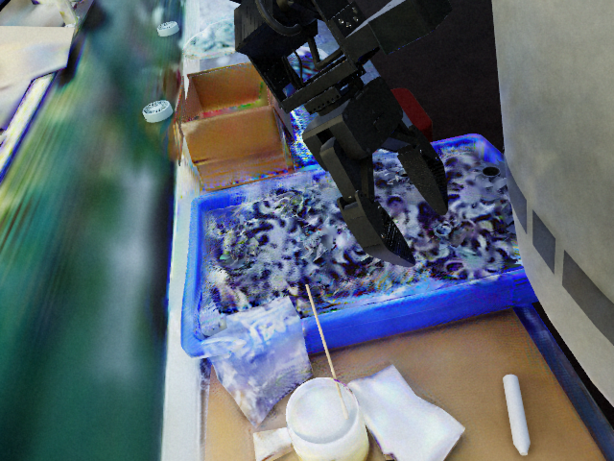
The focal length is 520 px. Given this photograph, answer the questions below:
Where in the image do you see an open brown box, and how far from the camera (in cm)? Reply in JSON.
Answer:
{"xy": [236, 134], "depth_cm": 85.0}

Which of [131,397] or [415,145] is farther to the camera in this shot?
[131,397]

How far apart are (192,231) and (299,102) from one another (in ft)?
1.021

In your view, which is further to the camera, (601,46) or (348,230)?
(348,230)

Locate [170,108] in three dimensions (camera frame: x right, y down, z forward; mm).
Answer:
(-312, -280, 1194)

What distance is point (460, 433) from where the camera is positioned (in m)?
0.494

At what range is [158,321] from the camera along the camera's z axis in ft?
2.364

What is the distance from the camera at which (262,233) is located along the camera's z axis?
69.1 cm

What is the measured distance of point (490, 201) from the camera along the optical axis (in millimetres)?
630

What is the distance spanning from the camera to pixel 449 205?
64.3cm

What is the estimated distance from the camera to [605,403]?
4.176 ft

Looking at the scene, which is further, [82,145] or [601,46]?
[82,145]

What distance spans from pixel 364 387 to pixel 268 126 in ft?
1.520

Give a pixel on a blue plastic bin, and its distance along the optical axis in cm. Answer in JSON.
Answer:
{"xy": [470, 297], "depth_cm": 55.8}

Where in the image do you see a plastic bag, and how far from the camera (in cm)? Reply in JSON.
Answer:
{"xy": [271, 333], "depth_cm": 54.9}

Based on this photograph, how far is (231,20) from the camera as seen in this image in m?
1.454

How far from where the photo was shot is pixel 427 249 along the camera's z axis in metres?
0.613

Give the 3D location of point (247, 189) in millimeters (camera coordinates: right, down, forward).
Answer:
(-88, -61, 778)

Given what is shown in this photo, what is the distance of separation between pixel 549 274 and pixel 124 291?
65.7cm

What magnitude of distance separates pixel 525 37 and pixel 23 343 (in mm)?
760
